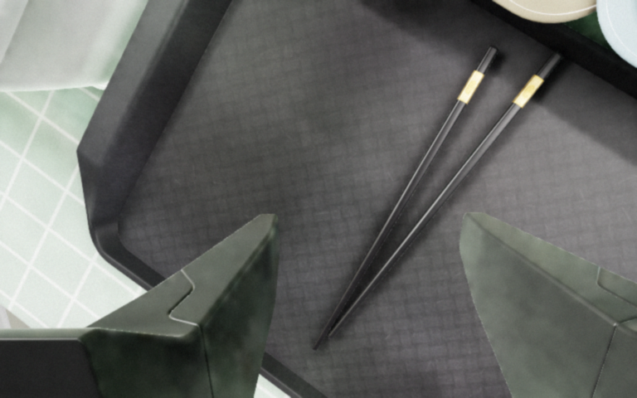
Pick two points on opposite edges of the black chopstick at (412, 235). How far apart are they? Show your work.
Physical size ≈ 23.6 cm
Edge pixels: (330, 338), (559, 52)
Size in pixels = √((559 − 330)² + (338 − 52)²) = 366 px
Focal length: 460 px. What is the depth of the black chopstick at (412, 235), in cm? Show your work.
Depth = focal length × physical size / size in pixels = 460 × 23.6 / 366 = 29.7 cm
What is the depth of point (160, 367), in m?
0.049
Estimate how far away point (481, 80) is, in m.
0.288
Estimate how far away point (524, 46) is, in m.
0.280
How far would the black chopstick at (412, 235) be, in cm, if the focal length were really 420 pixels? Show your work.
Depth = focal length × physical size / size in pixels = 420 × 23.6 / 366 = 27.1 cm
